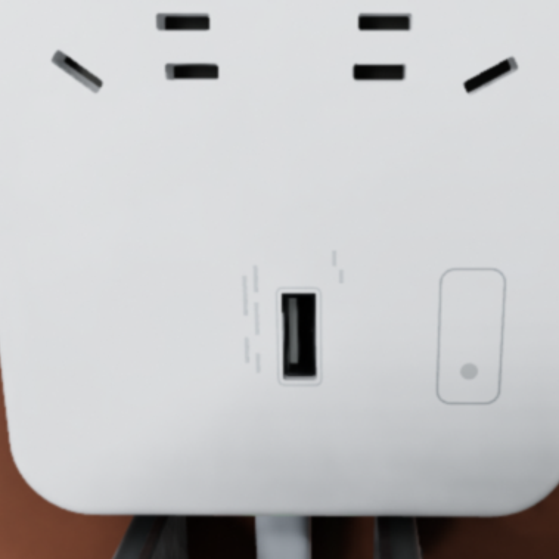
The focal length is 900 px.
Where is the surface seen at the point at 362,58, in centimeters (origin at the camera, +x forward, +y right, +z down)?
(12.4, 1.1, -3.0)

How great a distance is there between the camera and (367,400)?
0.134 meters

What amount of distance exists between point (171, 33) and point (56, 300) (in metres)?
0.041

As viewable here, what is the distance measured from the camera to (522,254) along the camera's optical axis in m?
0.127

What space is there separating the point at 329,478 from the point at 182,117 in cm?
5.8

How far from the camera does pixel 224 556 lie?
171 mm

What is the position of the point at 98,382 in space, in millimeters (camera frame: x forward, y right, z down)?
(137, -27, 16)

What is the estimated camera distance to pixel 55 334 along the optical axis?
0.445 ft

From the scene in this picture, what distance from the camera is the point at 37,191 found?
0.431ft

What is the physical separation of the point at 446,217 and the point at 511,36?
26mm

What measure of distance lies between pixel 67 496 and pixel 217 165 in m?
0.057

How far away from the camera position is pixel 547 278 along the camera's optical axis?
128 mm

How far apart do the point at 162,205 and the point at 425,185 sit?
37mm

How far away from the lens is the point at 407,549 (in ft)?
0.434

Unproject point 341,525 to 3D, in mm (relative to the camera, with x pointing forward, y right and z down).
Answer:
(168, 12, 47)

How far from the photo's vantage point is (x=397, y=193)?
127 millimetres

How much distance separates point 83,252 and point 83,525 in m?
0.065

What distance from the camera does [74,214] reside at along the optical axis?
0.431 ft
